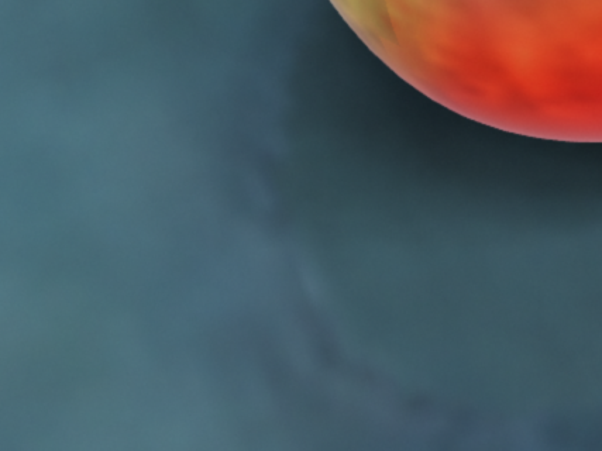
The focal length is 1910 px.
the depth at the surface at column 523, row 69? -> Roughly 16.5 centimeters
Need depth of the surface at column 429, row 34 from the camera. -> Roughly 16.6 centimeters
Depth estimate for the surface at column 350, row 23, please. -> Roughly 17.8 centimeters
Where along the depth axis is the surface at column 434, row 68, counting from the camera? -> Roughly 17.0 centimeters
